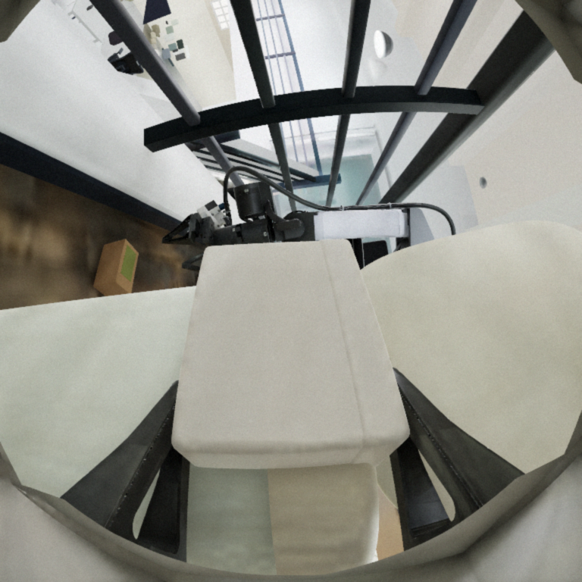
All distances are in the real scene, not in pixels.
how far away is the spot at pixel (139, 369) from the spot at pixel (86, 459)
It comes to 51 millimeters.
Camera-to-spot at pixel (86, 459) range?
Approximately 95 millimeters.
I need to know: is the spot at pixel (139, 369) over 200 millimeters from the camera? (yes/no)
No.
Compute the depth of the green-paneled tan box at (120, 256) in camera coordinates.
The depth is 572 millimeters.
